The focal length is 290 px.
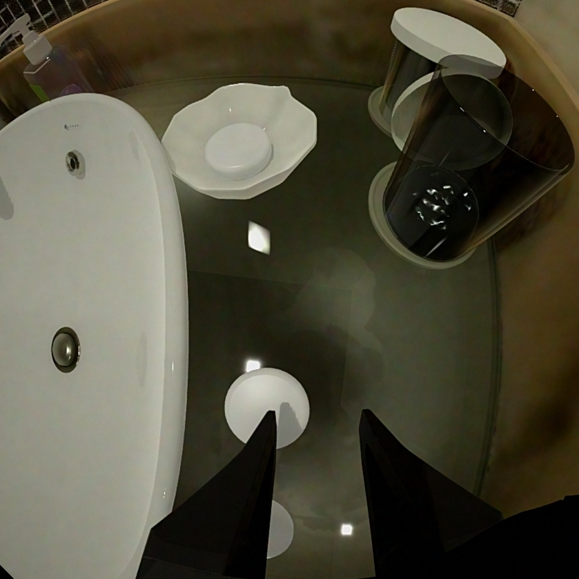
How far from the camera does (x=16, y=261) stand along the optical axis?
0.801 feet

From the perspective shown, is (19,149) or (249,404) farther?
(19,149)

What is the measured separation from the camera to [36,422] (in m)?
0.212

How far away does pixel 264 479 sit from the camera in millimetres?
95

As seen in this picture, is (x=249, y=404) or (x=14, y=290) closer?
(x=249, y=404)

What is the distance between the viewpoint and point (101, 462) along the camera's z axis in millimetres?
182

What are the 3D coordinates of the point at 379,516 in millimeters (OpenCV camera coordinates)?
(32, 86, 81)

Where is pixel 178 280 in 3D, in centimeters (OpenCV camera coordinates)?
(-4.7, -0.4, 11.7)

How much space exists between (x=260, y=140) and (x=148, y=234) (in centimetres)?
9.6

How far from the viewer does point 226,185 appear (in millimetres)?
165

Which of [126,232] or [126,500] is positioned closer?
[126,500]

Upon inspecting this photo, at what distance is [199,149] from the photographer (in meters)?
0.175

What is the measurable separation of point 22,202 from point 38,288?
10.6cm

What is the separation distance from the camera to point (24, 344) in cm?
24.5

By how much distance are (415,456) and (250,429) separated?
8.6 centimetres

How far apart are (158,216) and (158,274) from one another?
0.119 feet

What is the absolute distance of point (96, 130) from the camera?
181 mm

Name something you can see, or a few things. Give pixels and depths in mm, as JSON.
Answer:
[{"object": "dark glass tumbler", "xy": [488, 119], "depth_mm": 112}, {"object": "metallic sink drain plug", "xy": [63, 341], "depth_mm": 247}, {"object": "soap pump bottle", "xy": [59, 61], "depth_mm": 143}, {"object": "coaster", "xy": [387, 170], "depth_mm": 177}]
